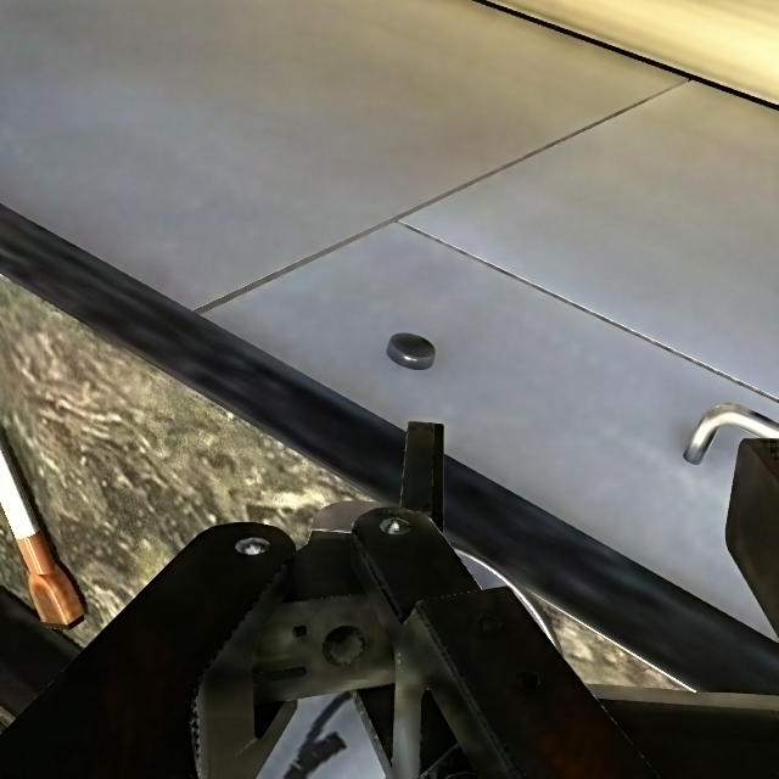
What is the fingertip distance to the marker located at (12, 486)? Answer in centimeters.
Distance is 29.7 centimeters.
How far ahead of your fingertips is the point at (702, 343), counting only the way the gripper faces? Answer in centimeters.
About 28.5 centimeters.
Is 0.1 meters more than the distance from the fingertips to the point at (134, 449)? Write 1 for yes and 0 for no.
0
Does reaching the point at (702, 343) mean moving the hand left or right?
Right, judging by the image.
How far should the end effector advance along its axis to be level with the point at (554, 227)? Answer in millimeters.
Roughly 385 millimeters ahead of the tips.
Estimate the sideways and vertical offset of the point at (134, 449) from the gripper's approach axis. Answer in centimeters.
The gripper should go 14.1 centimeters left and 6.8 centimeters down.
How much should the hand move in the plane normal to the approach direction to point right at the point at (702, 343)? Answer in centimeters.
To center the point at (702, 343) on the tool axis, the gripper moves 10.7 centimeters right and 6.2 centimeters down.
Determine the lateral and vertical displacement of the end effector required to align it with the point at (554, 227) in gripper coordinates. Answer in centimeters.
It's 4.3 centimeters right and 2.1 centimeters down.
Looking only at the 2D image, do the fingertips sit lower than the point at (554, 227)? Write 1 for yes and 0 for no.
1.
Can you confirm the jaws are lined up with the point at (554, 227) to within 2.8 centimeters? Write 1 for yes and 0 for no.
0
